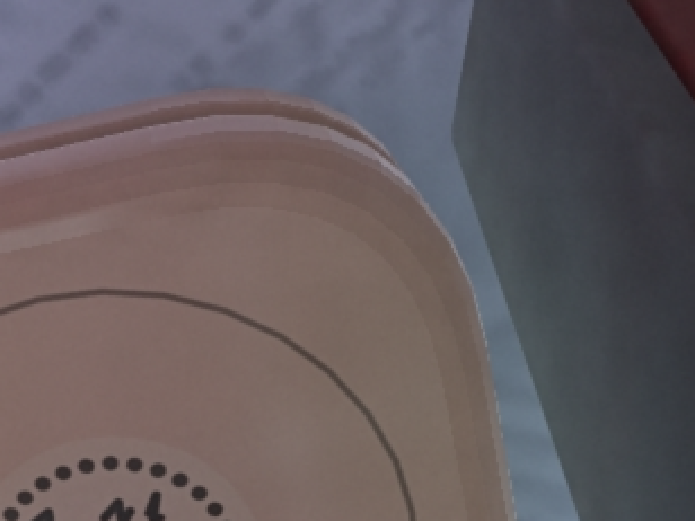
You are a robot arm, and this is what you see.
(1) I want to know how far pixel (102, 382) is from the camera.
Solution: 9.7 centimetres
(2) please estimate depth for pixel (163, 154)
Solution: 9.4 centimetres
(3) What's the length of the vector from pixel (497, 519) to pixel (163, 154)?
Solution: 4.3 centimetres
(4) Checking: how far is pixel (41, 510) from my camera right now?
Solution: 10.0 centimetres
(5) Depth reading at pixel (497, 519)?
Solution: 10.7 centimetres
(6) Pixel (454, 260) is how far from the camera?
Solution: 10.1 centimetres
